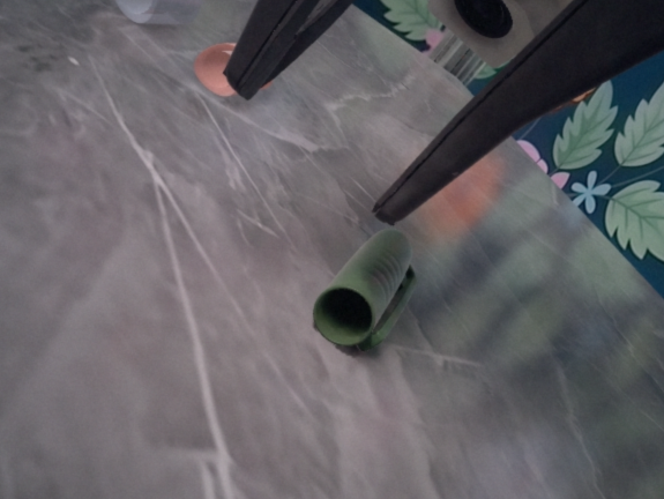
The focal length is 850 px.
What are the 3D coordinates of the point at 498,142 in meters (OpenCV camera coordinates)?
(0.030, -0.019, 0.152)

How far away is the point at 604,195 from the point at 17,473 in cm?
57.9

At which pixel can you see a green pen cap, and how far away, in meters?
(357,312), 0.195 meters

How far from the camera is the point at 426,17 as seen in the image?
788mm

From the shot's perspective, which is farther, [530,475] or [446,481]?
[530,475]

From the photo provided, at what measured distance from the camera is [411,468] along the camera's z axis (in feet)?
0.52

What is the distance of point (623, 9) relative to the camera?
137 mm

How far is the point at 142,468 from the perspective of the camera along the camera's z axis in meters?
0.11

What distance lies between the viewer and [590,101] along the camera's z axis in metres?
0.67

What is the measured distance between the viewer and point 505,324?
0.878ft

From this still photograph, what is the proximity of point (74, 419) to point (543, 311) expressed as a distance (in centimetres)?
22.7

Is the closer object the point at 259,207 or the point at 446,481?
the point at 446,481

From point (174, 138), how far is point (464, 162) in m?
0.09

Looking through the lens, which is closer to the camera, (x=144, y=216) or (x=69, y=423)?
(x=69, y=423)

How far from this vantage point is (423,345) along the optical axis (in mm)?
209

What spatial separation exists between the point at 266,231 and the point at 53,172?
0.188ft

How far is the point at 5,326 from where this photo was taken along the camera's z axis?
11.8 cm

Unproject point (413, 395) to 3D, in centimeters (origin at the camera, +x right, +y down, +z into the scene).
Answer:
(1.8, 3.2, 18.4)
